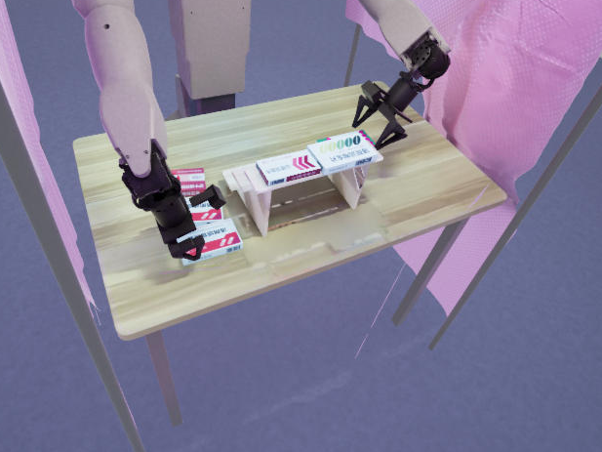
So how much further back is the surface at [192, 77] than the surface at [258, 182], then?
Estimated 13.0 in.
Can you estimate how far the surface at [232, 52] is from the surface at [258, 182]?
Estimated: 20.6 in.
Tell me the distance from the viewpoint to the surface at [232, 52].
46.5 in from the camera.
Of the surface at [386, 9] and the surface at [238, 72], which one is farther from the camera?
The more distant is the surface at [238, 72].
